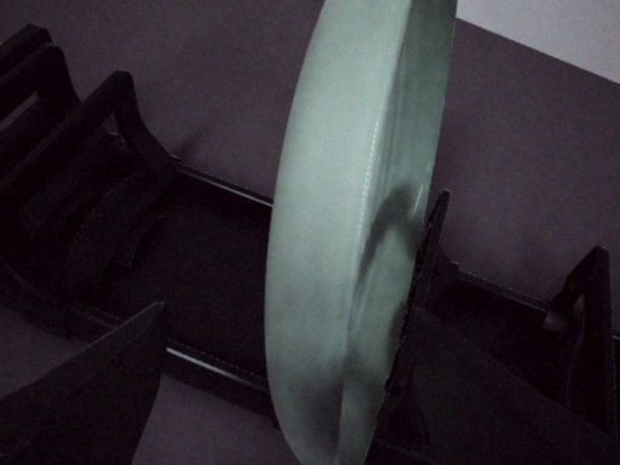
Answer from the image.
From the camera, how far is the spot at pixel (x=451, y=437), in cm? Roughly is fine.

10 centimeters

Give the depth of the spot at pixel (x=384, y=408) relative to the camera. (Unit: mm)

198 millimeters

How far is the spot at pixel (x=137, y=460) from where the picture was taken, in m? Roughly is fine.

0.22 meters

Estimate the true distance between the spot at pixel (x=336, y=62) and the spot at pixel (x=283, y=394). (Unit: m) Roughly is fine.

0.07 meters

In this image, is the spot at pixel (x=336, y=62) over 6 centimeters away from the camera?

yes

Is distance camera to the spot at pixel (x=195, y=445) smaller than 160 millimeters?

no

